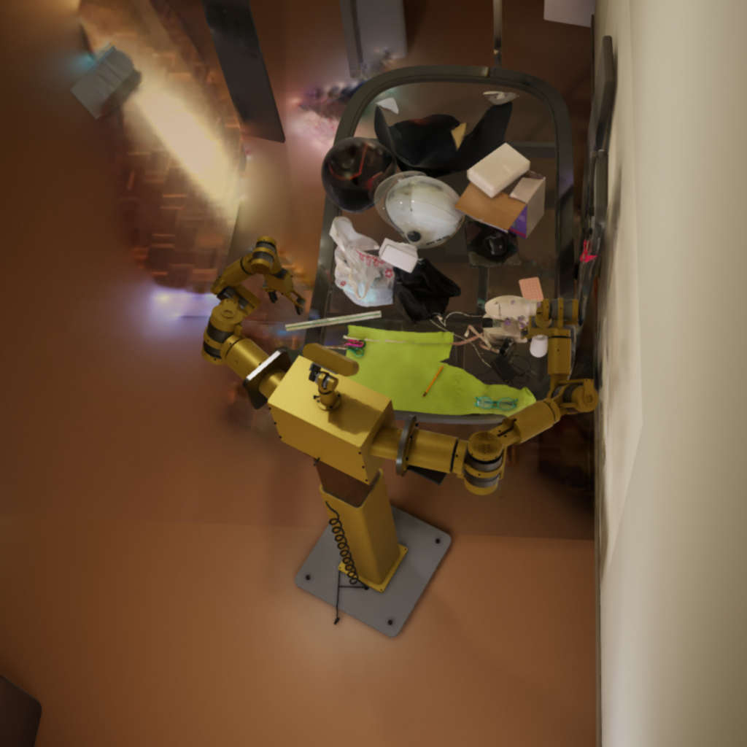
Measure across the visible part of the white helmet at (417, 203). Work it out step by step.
True span ≈ 30.2 cm
Endpoints: (389, 176), (451, 236)
Span in the image = sqrt((451 - 389)^2 + (236 - 176)^2) = 86 px
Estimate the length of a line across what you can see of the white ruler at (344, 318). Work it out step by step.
True span ≈ 33.5 cm
Endpoints: (286, 328), (381, 313)
Span in the image = sqrt((381 - 286)^2 + (328 - 313)^2) = 96 px
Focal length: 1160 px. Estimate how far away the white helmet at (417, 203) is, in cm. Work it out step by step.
Distance from the camera = focal length * true span / span in the image = 1160 * 30.2 / 86 = 407.3 cm
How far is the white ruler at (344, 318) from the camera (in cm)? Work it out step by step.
Distance from the camera = focal length * true span / span in the image = 1160 * 33.5 / 96 = 404.8 cm
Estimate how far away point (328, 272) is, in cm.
413.5
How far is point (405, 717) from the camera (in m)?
4.055
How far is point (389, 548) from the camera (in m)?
4.157
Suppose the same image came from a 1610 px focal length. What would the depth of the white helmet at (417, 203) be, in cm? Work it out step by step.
Distance from the camera = focal length * true span / span in the image = 1610 * 30.2 / 86 = 565.4 cm
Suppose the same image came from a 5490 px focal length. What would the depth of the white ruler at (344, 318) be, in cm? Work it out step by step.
Distance from the camera = focal length * true span / span in the image = 5490 * 33.5 / 96 = 1915.8 cm
